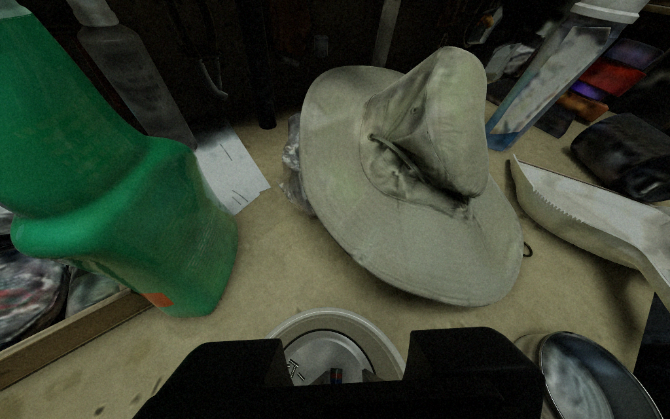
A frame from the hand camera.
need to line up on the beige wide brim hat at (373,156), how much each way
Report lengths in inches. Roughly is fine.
right by 2, then up by 6
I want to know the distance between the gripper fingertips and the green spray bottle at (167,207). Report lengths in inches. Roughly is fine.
6
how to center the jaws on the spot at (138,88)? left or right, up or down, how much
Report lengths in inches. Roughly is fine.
left by 9, then up by 9
